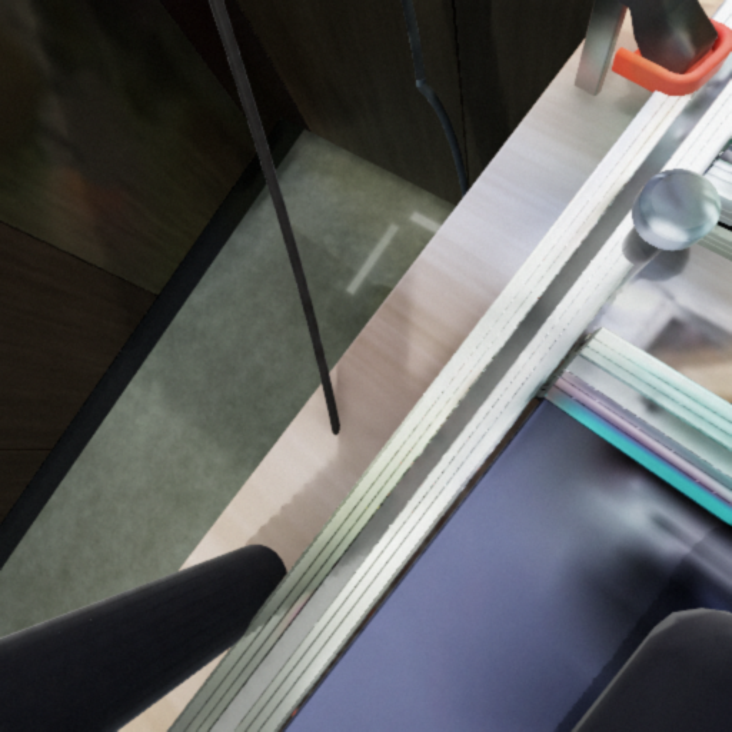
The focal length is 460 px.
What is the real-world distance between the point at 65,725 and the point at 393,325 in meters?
0.20

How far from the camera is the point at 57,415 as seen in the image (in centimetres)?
106.6

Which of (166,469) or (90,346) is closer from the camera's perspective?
(90,346)

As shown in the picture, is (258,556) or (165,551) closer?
(258,556)

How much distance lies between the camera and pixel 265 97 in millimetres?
1041

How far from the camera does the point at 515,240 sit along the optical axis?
0.797 ft

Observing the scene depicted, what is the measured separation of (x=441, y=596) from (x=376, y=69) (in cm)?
74.4

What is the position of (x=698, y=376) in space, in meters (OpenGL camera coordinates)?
(0.151, -0.005, -0.209)

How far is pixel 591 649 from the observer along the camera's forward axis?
0.17 m

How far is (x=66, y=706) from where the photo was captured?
11.5cm

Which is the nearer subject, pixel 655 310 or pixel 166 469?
pixel 655 310

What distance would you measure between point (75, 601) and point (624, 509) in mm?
1367

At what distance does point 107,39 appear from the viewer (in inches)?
28.88

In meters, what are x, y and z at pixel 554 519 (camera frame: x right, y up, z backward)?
(0.074, -0.060, -0.181)

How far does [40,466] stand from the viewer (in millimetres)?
1131

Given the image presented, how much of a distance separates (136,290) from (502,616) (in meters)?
1.08

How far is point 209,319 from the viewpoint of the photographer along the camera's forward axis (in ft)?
3.88
